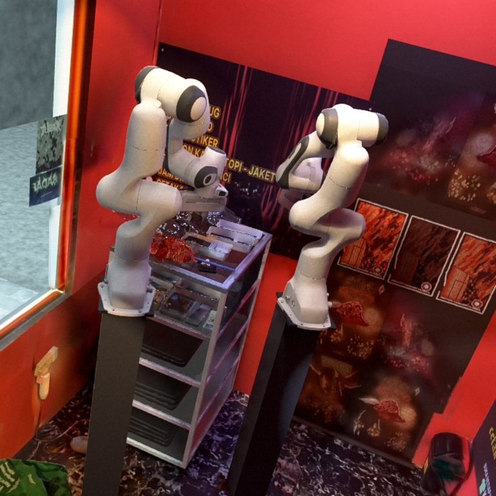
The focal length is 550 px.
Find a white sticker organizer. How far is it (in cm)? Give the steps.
Pixel: (235, 236)
Opposite edges: (206, 233), (252, 246)
Apparent size = √((252 - 206)² + (246 - 233)²) = 48 px
Real size ≈ 19.3 cm
Depth = focal length · real size / apparent size = 550 · 19.3 / 48 = 221.1 cm
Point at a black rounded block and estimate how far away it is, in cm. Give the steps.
Pixel: (439, 462)
Opposite edges: (426, 458), (468, 472)
Apparent size = √((468 - 426)² + (472 - 458)²) = 44 px
Real size ≈ 21.1 cm
Depth = focal length · real size / apparent size = 550 · 21.1 / 44 = 263.8 cm
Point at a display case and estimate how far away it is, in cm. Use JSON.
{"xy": [230, 310], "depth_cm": 214.1}
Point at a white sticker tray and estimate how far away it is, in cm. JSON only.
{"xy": [259, 234], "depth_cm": 236.3}
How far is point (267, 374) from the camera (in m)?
2.046
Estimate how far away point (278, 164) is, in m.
2.413
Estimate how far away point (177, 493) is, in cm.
232.0
